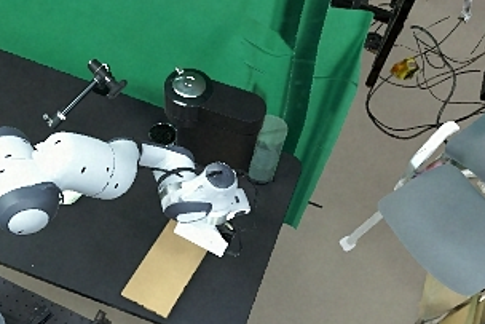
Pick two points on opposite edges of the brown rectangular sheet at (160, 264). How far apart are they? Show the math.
Actual size: about 14.9 cm
Endpoints: (145, 255), (188, 282)
Size in pixels = sqrt((188 - 145)^2 + (282 - 255)^2) = 51 px
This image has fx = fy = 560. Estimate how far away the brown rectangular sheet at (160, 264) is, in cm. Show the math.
Distance = focal length * actual size / size in pixels = 560 * 14.9 / 51 = 163.6 cm
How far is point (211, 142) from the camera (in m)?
1.647
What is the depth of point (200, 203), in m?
1.260
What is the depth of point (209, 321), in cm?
156.2
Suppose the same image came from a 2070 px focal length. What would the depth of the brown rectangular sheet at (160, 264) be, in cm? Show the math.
Distance = focal length * actual size / size in pixels = 2070 * 14.9 / 51 = 604.8 cm
